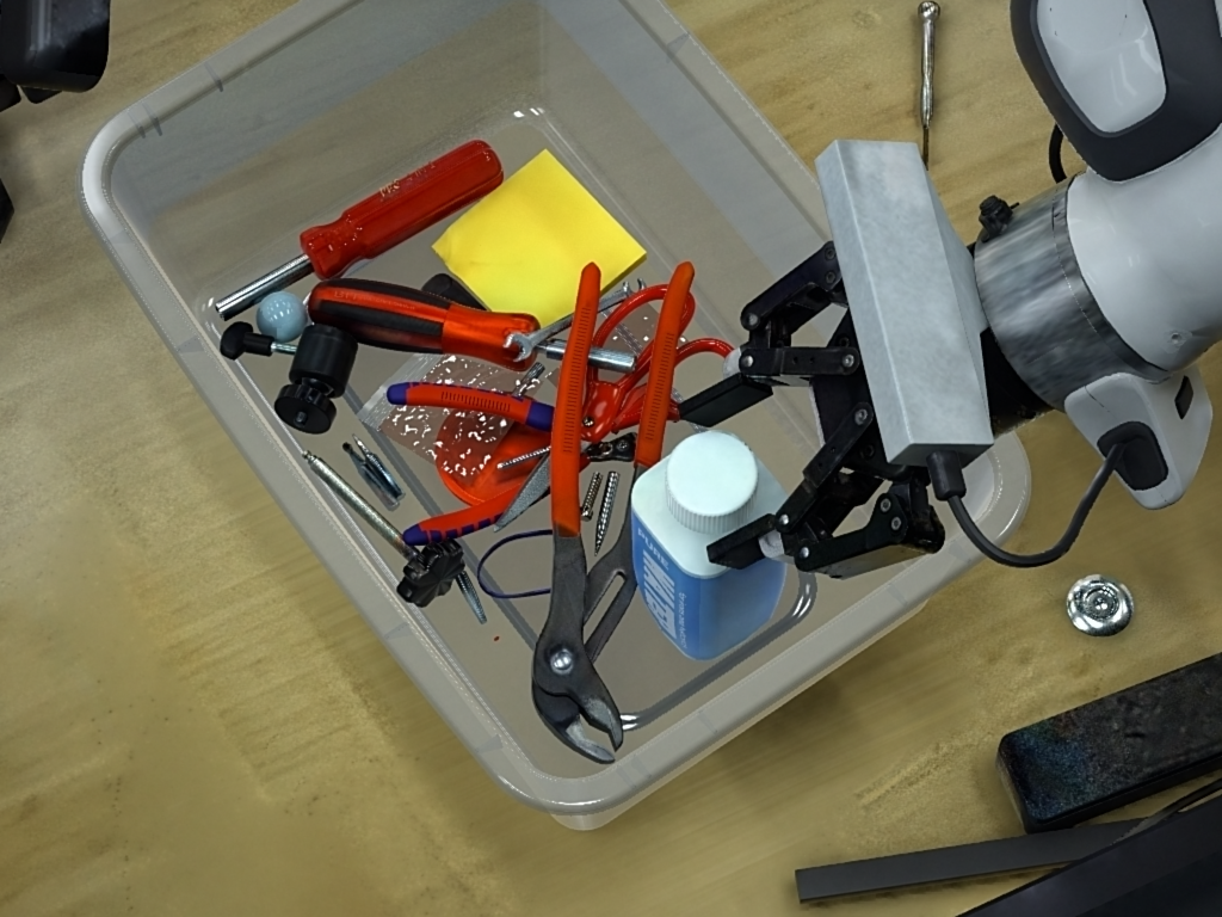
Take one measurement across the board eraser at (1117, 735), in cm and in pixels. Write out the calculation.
Physical size ≈ 4.9 cm
Edges: (1103, 697), (1142, 798)
Size in pixels = √((1142 − 1103)² + (798 − 697)²) = 108 px
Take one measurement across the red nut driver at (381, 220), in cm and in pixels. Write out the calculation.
Physical size ≈ 15.6 cm
Edges: (218, 312), (497, 155)
Size in pixels = √((497 − 218)² + (312 − 155)²) = 320 px
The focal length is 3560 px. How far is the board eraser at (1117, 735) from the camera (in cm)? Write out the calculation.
Depth = focal length × physical size ÷ size in pixels = 3560 × 4.9 ÷ 108 = 161.5 cm
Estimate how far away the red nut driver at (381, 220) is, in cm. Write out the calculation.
Depth = focal length × physical size ÷ size in pixels = 3560 × 15.6 ÷ 320 = 173.6 cm
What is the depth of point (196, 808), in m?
1.630
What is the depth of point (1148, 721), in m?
1.609
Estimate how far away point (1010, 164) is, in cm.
176.1
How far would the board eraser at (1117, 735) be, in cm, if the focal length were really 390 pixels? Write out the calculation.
Depth = focal length × physical size ÷ size in pixels = 390 × 4.9 ÷ 108 = 17.7 cm
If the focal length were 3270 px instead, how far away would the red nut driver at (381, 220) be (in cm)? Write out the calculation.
Depth = focal length × physical size ÷ size in pixels = 3270 × 15.6 ÷ 320 = 159.4 cm
